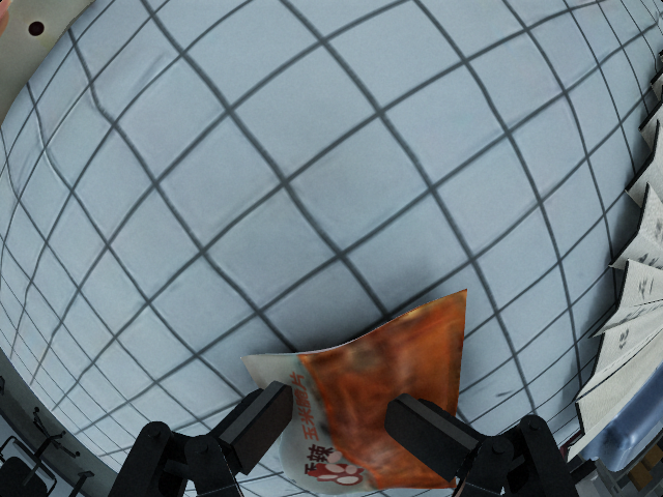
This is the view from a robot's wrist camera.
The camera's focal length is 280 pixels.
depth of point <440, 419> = 8.2 cm
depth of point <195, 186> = 10.7 cm
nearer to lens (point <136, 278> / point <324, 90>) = point <324, 90>
